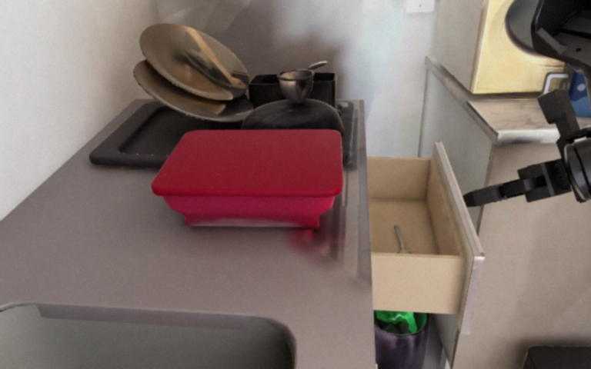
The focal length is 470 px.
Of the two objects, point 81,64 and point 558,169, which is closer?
point 558,169

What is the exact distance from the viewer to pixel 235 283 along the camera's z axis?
0.50m

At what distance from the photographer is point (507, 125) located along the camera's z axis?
2.834ft

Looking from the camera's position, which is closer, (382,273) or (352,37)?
(382,273)

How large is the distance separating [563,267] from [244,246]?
2.619ft

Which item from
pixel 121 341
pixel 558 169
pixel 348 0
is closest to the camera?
pixel 121 341

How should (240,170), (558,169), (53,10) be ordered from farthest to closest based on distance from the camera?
(53,10)
(558,169)
(240,170)

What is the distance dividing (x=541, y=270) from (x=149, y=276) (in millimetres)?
864

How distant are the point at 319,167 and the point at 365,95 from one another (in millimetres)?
850

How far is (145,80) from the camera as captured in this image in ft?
2.62

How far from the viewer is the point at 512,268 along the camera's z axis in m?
1.01

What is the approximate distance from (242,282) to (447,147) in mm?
814

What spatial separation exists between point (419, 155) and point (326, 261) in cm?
99.3

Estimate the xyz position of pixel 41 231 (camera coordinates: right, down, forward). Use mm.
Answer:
(-324, 60, 595)

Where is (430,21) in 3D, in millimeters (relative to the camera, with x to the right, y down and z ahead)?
(365, -443, 1259)

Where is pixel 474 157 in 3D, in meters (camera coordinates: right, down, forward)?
(0.375, -0.057, 0.976)

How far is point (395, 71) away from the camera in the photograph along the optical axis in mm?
1327

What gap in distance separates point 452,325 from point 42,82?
3.390 feet

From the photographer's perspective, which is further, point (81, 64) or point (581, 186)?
point (81, 64)

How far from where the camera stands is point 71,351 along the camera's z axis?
20.35 inches

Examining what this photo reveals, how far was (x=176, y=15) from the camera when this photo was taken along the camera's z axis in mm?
1248

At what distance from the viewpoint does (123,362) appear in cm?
51.7

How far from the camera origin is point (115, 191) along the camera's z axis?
67.8 cm
